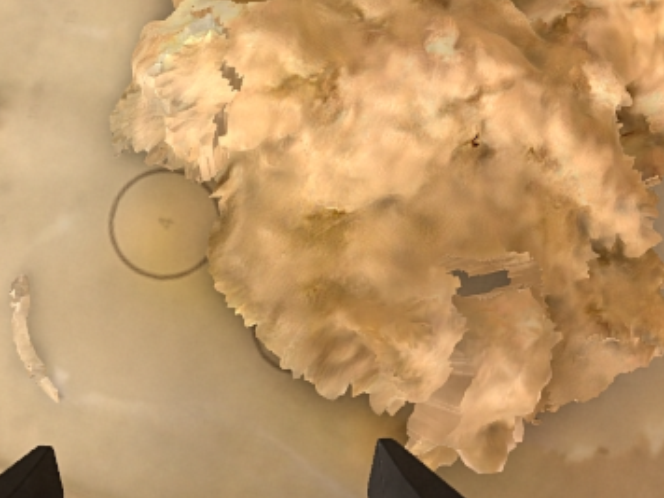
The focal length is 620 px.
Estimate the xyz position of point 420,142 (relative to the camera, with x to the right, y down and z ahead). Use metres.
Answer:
(0.031, -0.037, 0.209)

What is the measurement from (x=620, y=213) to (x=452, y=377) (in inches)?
3.75

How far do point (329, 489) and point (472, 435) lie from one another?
0.223 feet

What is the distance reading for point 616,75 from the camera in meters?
0.226

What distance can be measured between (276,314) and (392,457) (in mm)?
128

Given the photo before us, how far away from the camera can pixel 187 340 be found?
22.8 cm

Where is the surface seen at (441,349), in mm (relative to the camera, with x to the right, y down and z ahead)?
(33, 30, 182)

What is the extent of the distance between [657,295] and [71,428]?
238 mm

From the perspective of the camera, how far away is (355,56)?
211 millimetres

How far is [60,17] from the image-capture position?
0.238 m

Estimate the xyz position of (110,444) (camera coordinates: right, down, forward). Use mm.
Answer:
(-85, 75, 217)

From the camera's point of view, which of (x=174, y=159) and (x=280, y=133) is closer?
(x=280, y=133)

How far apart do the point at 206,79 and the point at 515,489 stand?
0.201 metres

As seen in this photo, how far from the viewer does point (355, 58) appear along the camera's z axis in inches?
8.27

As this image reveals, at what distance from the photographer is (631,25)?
23.4 centimetres

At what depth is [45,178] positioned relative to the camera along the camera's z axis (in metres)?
0.228

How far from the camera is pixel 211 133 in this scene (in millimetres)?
197

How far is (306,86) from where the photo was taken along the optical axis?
0.670 feet

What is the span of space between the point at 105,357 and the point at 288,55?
131 mm

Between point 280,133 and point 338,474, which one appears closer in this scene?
point 280,133
